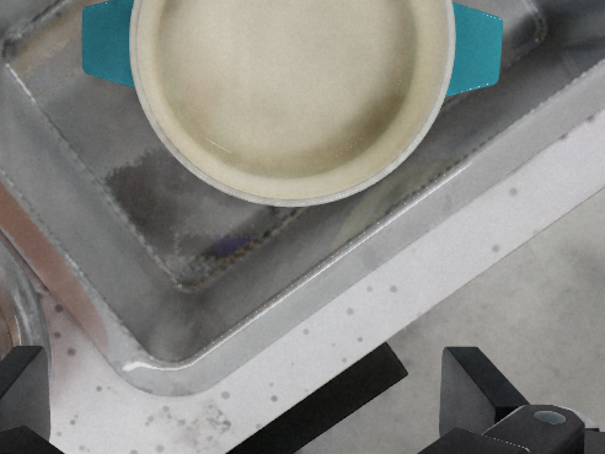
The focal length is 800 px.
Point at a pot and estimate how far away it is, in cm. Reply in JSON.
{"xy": [331, 62], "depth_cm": 35.9}
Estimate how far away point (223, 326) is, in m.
0.315
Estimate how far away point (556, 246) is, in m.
0.889
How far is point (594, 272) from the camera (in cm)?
89.4
